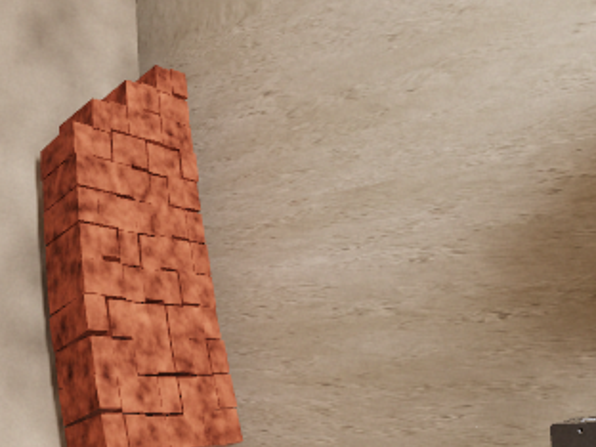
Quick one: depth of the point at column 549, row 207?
approximately 5.5 ft

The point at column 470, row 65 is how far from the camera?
approximately 6.2 ft

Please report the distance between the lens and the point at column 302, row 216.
approximately 7.3 ft

